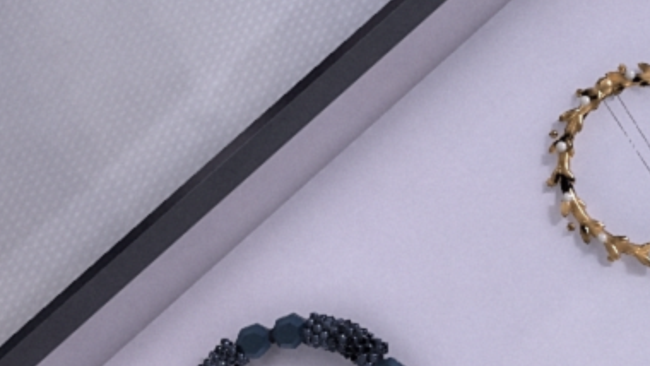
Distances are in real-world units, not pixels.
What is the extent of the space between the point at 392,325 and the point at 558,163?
0.162ft

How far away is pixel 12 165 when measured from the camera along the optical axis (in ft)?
0.968

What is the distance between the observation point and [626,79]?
0.876ft

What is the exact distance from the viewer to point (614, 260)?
0.260m

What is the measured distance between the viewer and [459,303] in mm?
264

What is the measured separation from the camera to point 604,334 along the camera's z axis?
0.257m

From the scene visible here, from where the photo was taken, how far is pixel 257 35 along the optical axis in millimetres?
292

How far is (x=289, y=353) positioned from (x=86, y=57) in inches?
3.37

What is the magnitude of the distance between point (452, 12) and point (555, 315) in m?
0.066

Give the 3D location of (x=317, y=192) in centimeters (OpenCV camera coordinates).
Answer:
(-0.2, 0.2, 27.6)

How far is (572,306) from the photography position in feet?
0.851

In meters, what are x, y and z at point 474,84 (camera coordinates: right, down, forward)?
(0.033, -0.022, 0.276)

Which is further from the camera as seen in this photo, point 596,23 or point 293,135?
point 596,23

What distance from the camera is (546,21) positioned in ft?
0.906

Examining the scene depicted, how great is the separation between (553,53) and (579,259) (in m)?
0.046

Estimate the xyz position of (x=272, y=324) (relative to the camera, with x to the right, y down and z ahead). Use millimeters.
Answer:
(-11, 30, 271)

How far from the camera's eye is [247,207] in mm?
264

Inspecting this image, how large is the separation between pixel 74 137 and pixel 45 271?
0.031 meters

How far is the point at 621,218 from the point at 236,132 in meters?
0.088
